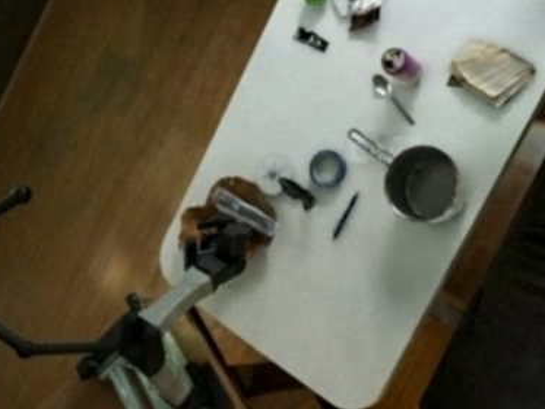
### What distance is there between the purple soda can @ column 404, row 62 and the silver metal pot @ column 424, row 187?
Options: 0.58 meters | 0.16 meters | 0.30 meters | 0.08 meters
0.30 meters

### Compute the depth of the purple soda can @ column 404, row 62 in camera coordinates.
Options: 0.17 meters | 1.74 meters | 0.81 meters | 0.37 meters
1.74 meters

### Depth estimate for the silver metal pot @ column 424, row 187, please.
Options: 3.51 meters | 1.80 meters
1.80 meters

